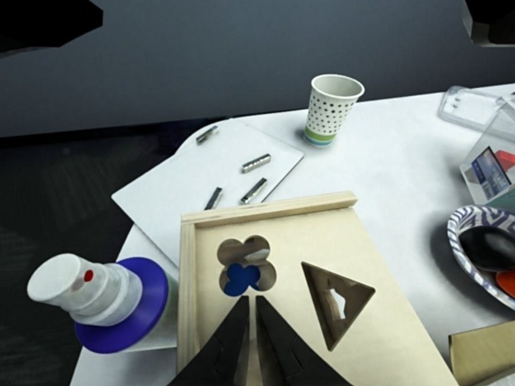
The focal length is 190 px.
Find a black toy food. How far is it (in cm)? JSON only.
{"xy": [501, 250], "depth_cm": 22.2}
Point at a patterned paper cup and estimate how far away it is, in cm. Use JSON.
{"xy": [328, 121], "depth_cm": 35.2}
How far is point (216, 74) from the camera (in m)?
1.42
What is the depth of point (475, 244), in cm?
24.0
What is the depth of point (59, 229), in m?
1.13
